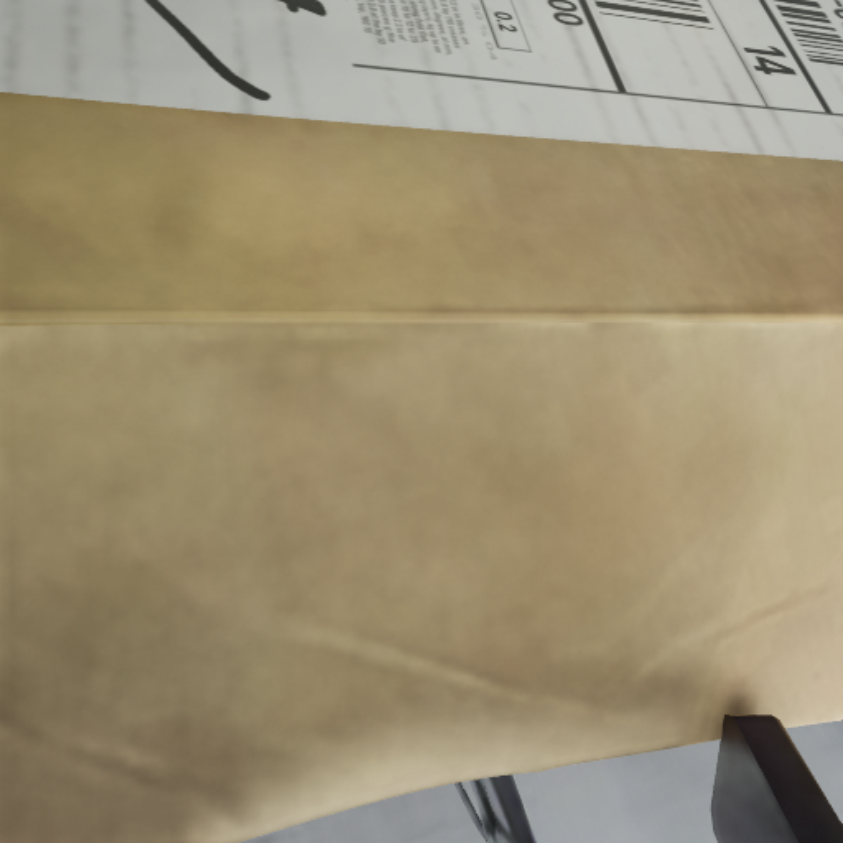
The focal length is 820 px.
TCP delta to point (x=675, y=191) ... 1.4 inches to the right, 3.0 inches up, 0.3 inches forward
point (x=684, y=111) position wrt fingertips ... 1.5 inches to the right, 3.5 inches up, 0.8 inches forward
point (x=600, y=61) left/right of gripper ... right
required vertical fingertip shift to point (x=600, y=61), wrist frame ... 3.7 inches up
